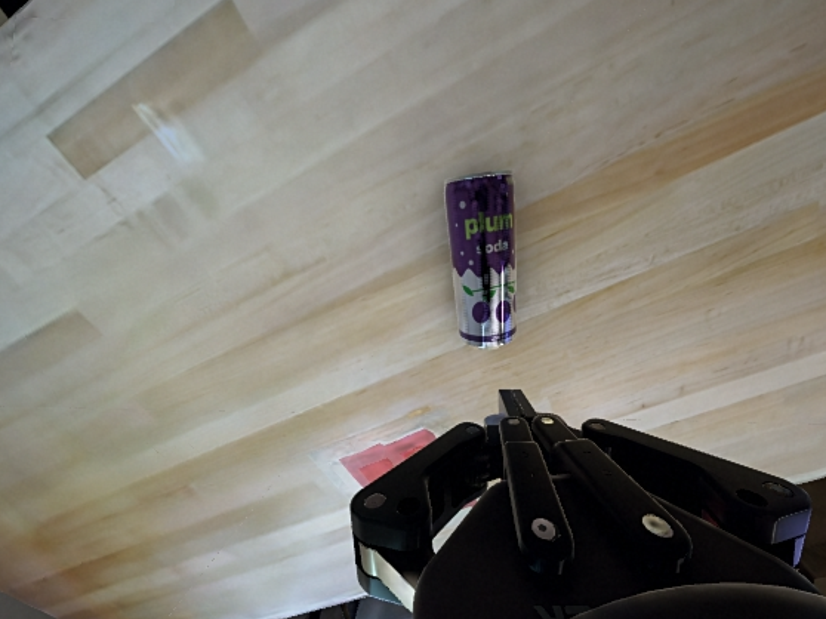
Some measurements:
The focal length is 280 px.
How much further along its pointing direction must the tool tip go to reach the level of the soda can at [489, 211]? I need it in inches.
2.0 inches
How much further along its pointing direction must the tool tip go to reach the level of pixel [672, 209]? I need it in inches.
4.1 inches
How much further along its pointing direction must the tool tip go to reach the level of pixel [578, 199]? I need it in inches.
4.0 inches
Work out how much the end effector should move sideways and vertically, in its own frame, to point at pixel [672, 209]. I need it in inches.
right: 6.2 inches and up: 5.2 inches
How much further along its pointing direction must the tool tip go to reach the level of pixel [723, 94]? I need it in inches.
3.4 inches
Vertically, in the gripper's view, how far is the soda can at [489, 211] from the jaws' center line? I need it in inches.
up: 4.7 inches
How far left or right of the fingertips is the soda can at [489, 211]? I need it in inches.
left: 0.3 inches
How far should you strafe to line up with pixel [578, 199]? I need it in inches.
right: 2.9 inches
